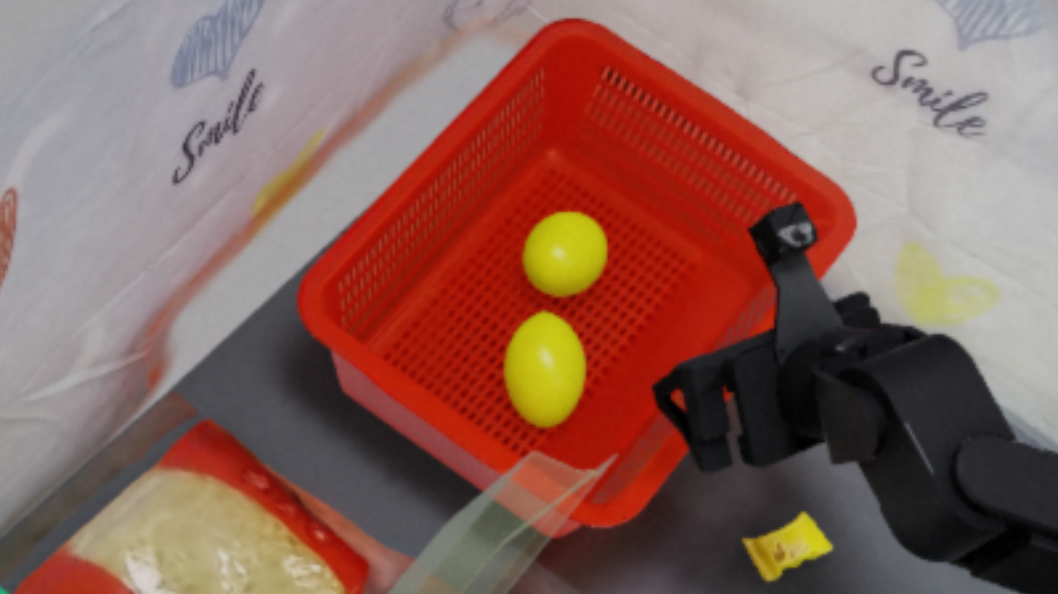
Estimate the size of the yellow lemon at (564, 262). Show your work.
True size ≈ 5.8 cm
Edge pixels: (564, 212), (564, 297)
Size in pixels = 297 − 212 = 85 px
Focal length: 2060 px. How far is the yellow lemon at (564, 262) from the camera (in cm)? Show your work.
Depth = focal length × true size ÷ size in pixels = 2060 × 5.8 ÷ 85 = 140.6 cm
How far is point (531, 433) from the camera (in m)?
1.388
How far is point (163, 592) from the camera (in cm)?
126.3
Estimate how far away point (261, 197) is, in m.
1.338
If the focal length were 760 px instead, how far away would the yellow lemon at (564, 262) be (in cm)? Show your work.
Depth = focal length × true size ÷ size in pixels = 760 × 5.8 ÷ 85 = 51.9 cm
